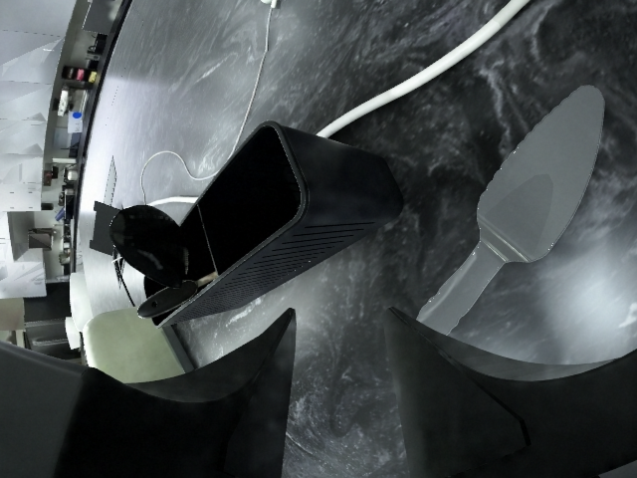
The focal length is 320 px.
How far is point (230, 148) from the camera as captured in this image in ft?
1.258

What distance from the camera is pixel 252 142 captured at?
0.174 m

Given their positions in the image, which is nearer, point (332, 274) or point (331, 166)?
point (331, 166)

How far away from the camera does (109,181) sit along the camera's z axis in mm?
892

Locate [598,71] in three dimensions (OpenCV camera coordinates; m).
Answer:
(0.179, -0.107, 0.127)

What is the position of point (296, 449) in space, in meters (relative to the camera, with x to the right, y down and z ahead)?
(-0.027, 0.252, 0.323)

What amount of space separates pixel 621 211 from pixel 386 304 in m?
0.185

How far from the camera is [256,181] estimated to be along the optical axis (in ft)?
0.718

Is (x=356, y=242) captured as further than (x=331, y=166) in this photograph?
Yes

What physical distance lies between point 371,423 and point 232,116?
38.6cm

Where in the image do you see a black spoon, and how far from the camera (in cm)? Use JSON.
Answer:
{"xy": [136, 231], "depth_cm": 15.9}

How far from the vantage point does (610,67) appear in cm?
12.0

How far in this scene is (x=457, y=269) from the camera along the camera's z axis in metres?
0.205

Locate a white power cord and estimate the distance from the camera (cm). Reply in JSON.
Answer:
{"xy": [465, 49], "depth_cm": 16.7}

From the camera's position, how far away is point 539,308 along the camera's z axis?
0.166 m

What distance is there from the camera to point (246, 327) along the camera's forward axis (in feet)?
1.218

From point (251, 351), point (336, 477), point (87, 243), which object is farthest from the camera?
point (87, 243)

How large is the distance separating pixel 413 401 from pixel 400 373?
0.050 feet

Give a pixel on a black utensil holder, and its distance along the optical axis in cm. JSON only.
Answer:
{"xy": [243, 229], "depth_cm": 23.3}

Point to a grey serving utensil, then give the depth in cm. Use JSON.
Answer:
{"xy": [541, 206], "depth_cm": 16.3}

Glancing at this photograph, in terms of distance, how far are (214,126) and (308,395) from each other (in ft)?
1.195
